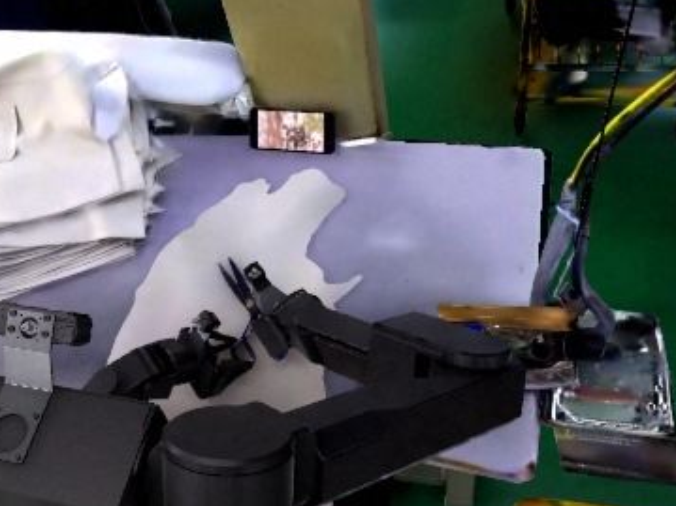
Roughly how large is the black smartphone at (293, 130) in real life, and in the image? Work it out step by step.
Real size ~ 16.9 cm
Opposite edges: (248, 128), (337, 132)
Size in pixels = sqrt((337 - 248)**2 + (132 - 128)**2) = 89 px
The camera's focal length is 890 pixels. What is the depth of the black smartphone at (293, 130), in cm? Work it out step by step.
Depth = focal length * real size / size in pixels = 890 * 16.9 / 89 = 169.0 cm
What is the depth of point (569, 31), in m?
2.308
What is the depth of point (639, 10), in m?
2.173
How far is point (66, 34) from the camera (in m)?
1.676
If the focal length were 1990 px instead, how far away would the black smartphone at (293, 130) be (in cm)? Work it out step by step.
Depth = focal length * real size / size in pixels = 1990 * 16.9 / 89 = 377.9 cm
